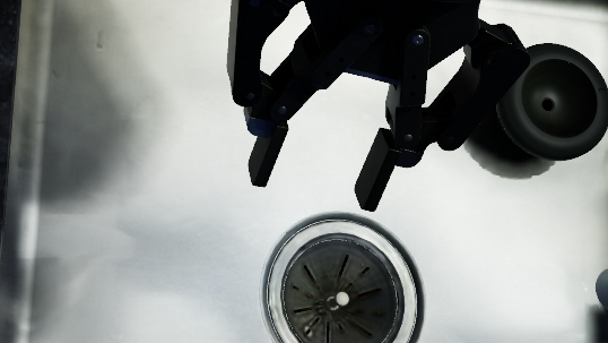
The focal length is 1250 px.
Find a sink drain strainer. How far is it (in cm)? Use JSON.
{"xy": [336, 325], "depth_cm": 91.8}
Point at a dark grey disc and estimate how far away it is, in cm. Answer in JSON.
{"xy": [537, 116], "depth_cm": 92.9}
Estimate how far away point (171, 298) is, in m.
0.87
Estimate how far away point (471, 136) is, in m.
0.95
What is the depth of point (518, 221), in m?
0.94
